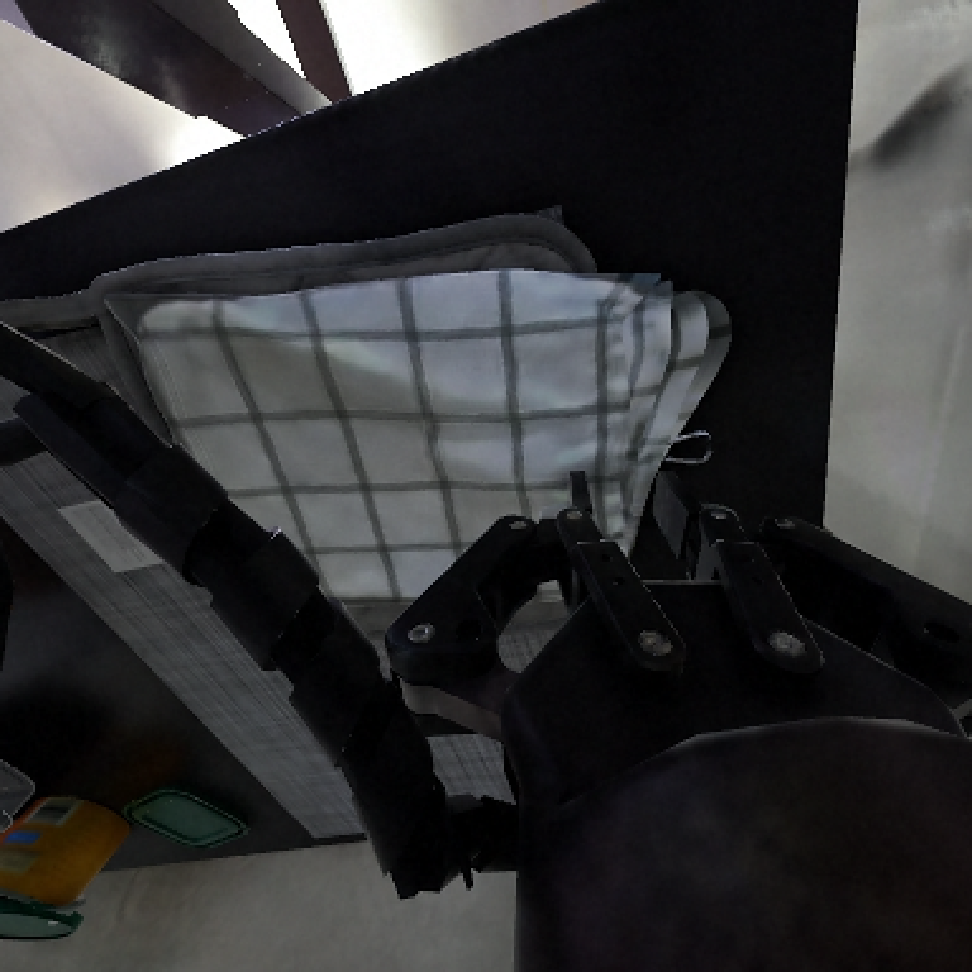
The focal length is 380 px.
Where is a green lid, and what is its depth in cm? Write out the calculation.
Location: (186, 826)
Opposite edges: (141, 795), (235, 839)
Apparent size = sqrt((235 - 141)**2 + (839 - 795)**2) = 104 px
True size ~ 9.3 cm
Distance from the camera = focal length * true size / apparent size = 380 * 9.3 / 104 = 34.0 cm
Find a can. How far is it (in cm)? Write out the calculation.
Location: (59, 841)
Opposite edges: (5, 831), (77, 908)
Apparent size = sqrt((77 - 5)**2 + (908 - 831)**2) = 105 px
True size ~ 9.2 cm
Distance from the camera = focal length * true size / apparent size = 380 * 9.2 / 105 = 33.3 cm
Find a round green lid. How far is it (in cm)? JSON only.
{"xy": [8, 927], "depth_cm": 30.9}
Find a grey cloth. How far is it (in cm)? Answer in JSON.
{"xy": [327, 269], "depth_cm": 14.8}
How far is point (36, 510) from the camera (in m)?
0.207
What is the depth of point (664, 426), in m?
0.171
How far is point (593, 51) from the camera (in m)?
0.128
